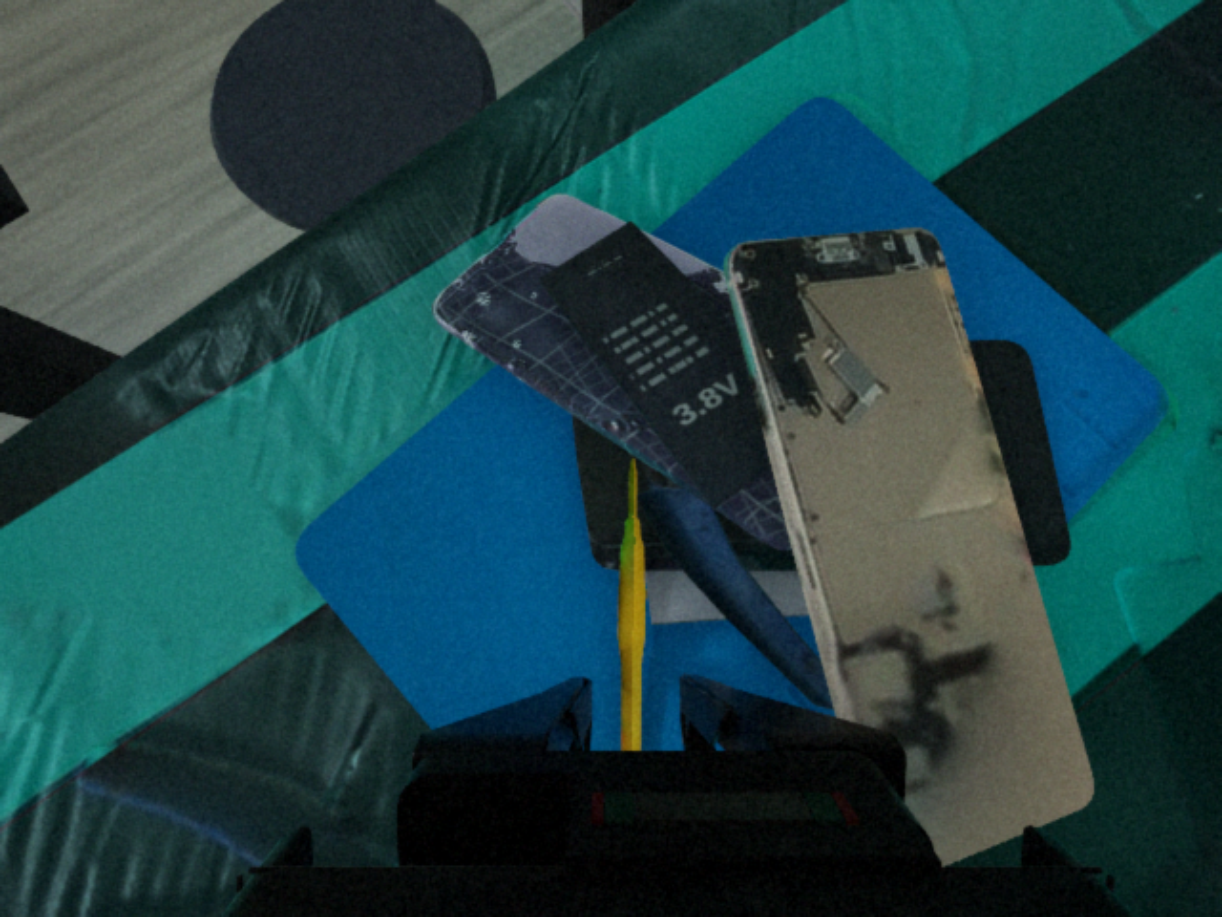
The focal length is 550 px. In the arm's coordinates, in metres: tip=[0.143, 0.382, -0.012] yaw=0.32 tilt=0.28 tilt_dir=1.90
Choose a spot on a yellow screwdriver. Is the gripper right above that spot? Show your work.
Yellow screwdriver: pixel (631, 690)
Going straight down, the gripper lands at: (633, 688)
Offset right in the image ≈ -0.001 m
Offset up in the image ≈ -0.001 m
Image right, in the arm's axes = (cos(yaw), sin(yaw)) = (cos(0.32), sin(0.32)) = (0.949, 0.315)
Image up, in the arm's axes = (-sin(yaw), cos(yaw)) = (-0.315, 0.949)
Move = offset right × image right + offset up × image up = -0.001 × (0.949, 0.315) + (-0.001) × (-0.315, 0.949) = (-0.001, -0.001) m
Goal = tip + move = (0.143, 0.382) + (-0.001, -0.001) = (0.142, 0.381) m
Distance to move = √((-0.001)² + (-0.001)²) = 0.001 m
Lined up (within 0.02 m)? 0.001 < 0.02, so yes
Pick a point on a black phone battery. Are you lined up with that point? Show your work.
Black phone battery: pixel (631, 297)
Going straight down, the gripper lands at: (633, 688)
Offset right in the image ≈ -0.001 m
Offset up in the image ≈ 0.129 m
Image right, in the arm's axes = (cos(yaw), sin(yaw)) = (cos(0.32), sin(0.32)) = (0.949, 0.315)
Image up, in the arm's axes = (-sin(yaw), cos(yaw)) = (-0.315, 0.949)
Move = offset right × image right + offset up × image up = -0.001 × (0.949, 0.315) + 0.129 × (-0.315, 0.949) = (-0.042, 0.122) m
Goal = tip + move = (0.143, 0.382) + (-0.042, 0.122) = (0.101, 0.504) m
Distance to move = √((-0.042)² + 0.122²) = 0.129 m
Lined up (within 0.02 m)? 0.129 ≥ 0.02, so no
